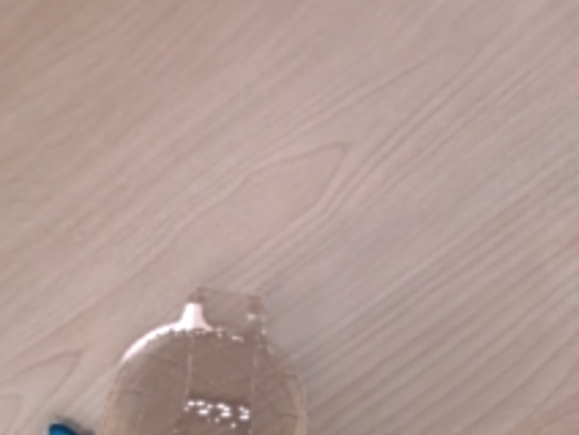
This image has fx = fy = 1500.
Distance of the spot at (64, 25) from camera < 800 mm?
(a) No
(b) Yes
b

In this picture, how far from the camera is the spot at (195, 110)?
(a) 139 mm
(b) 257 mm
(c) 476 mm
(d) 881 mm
c

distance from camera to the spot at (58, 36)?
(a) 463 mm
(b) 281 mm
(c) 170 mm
a

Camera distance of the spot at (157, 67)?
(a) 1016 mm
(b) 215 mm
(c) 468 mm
c

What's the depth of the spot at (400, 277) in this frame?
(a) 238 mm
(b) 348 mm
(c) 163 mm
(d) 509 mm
d

